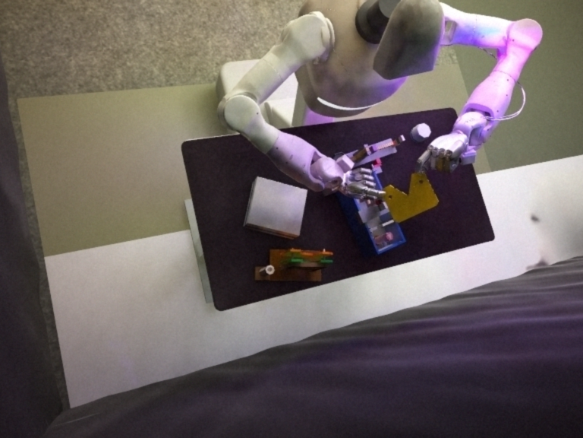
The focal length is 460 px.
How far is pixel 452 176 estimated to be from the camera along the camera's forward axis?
1.916 metres

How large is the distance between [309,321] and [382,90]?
1356 millimetres

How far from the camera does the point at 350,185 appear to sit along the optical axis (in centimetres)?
143.6

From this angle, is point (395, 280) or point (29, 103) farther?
point (395, 280)

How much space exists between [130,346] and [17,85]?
133.0cm

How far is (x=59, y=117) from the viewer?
2.224 meters

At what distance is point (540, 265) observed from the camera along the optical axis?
2908 mm

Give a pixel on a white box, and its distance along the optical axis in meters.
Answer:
[280, 207], 1.586 meters

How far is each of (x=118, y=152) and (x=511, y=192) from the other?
2.380 meters

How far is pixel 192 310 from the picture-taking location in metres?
2.225

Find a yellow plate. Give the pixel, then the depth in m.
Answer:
[410,208], 1.435 m

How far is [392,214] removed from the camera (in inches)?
57.47

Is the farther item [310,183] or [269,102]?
[269,102]

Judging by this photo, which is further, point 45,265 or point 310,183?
point 45,265

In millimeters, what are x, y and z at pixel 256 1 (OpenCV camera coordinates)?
(-204, -1261, 2671)

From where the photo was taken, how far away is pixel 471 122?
4.518 ft

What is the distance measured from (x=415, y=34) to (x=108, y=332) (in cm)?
177.9

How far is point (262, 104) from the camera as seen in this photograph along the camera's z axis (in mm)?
2307

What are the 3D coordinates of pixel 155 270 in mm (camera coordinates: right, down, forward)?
(-650, 245, 2212)
